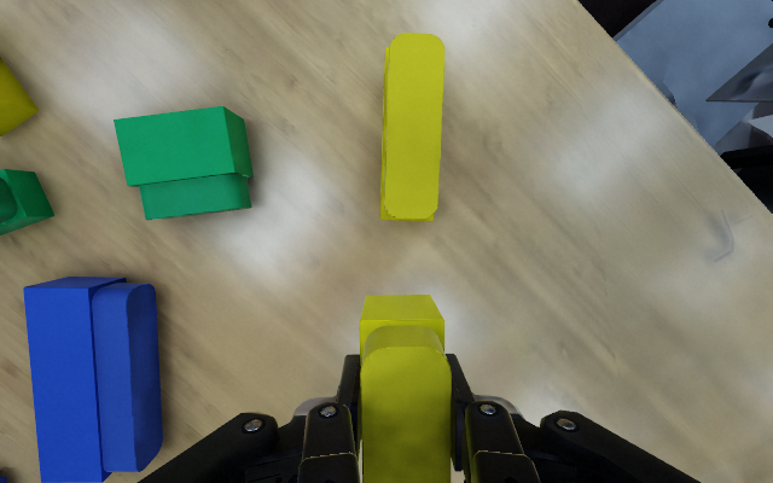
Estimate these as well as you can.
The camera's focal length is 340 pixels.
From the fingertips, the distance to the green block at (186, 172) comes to 16.7 cm.
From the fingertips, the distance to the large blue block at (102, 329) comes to 19.3 cm.
